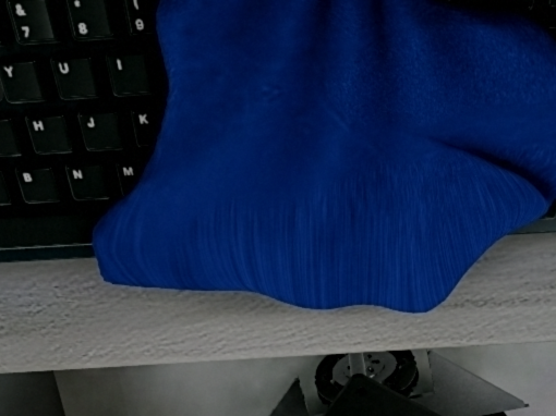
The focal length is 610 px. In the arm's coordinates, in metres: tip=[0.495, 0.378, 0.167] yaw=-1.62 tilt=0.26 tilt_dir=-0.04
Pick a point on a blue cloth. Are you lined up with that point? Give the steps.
Blue cloth: at (427, 93)
Where the gripper would land: (299, 28)
Error right in the image ≈ 0.041 m
Error up in the image ≈ -0.021 m
Image right, in the arm's axes = (cos(yaw), sin(yaw)) = (cos(-1.62), sin(-1.62)) = (-0.049, -0.999)
Image up, in the arm's axes = (-sin(yaw), cos(yaw)) = (0.999, -0.049)
Move = error right × image right + error up × image up = 0.041 × (-0.049, -0.999) + (-0.021) × (0.999, -0.049) = (-0.023, -0.040) m
New position = tip + move = (0.495, 0.378) + (-0.023, -0.040) = (0.472, 0.338) m
Distance to move = √((-0.023)² + (-0.040)²) = 0.046 m
Lined up (within 0.02 m)? 0.046 ≥ 0.02, so no
